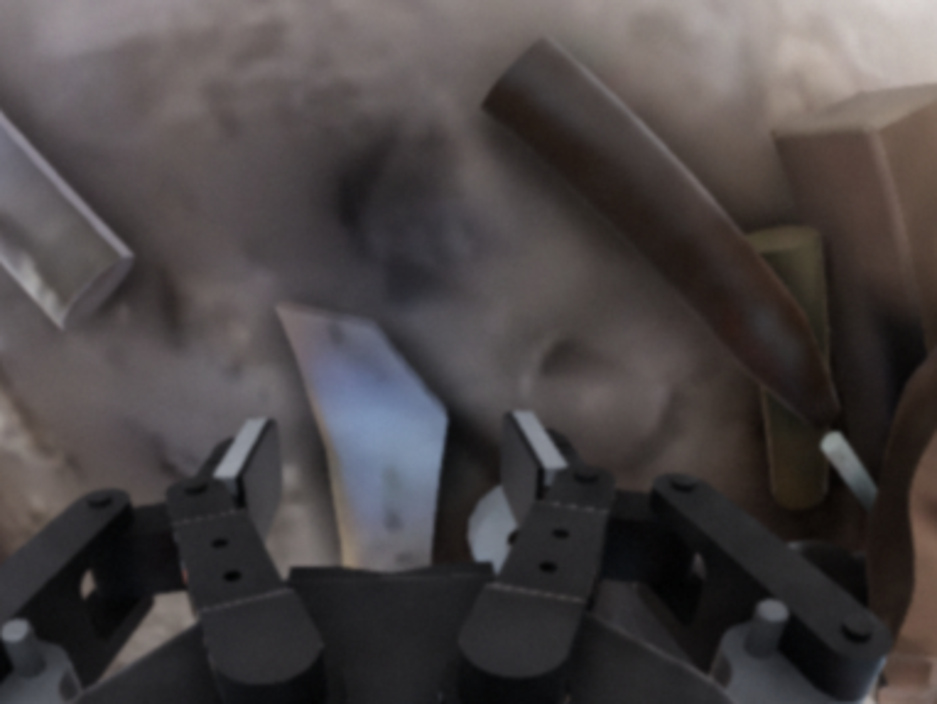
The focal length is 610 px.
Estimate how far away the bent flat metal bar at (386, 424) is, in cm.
16.0
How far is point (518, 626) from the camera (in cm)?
6.2
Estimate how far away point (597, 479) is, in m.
0.110
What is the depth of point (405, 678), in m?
0.066
